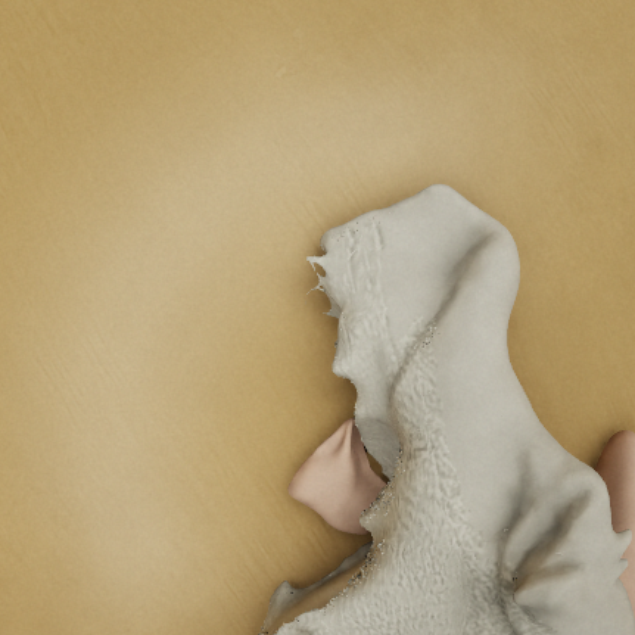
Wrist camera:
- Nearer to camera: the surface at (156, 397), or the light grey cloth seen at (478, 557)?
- The light grey cloth seen at (478, 557)
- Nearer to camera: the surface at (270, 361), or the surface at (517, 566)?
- The surface at (517, 566)
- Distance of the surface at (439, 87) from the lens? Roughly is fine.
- Around 28 centimeters
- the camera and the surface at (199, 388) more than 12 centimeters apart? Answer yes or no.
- Yes
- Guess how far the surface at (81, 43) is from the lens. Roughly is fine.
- Around 27 centimeters
